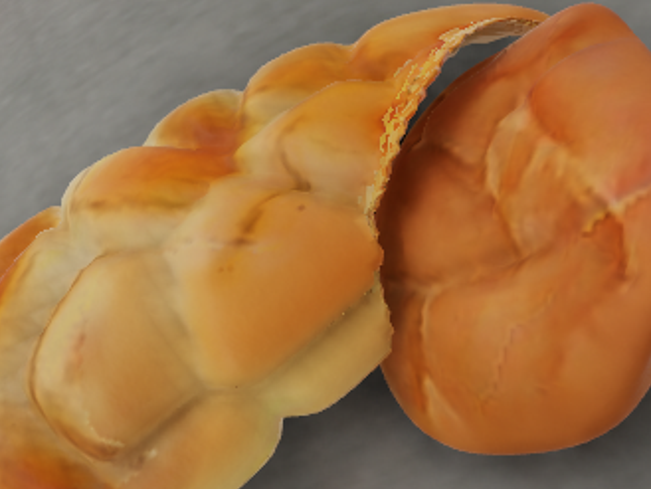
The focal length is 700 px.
Would you say the golden braided bread @ column 40, row 470 sits under 30 cm away from the camera?

yep

Which sits in front relative to the camera, pixel column 416, row 185 or the round orange bread roll @ column 594, row 137? Reply in plain English.

It looks like the round orange bread roll @ column 594, row 137 is nearer.

Find the depth of pixel column 97, row 42. Reply in plain English.

Looks like 19.0 cm.

What's the camera depth reading for pixel column 145, row 282? Reply in plain English.

Depth: 11.4 cm.

How far away from the viewer does pixel column 341, row 280 sit? Reply in plain English.

Its depth is about 11.1 cm.

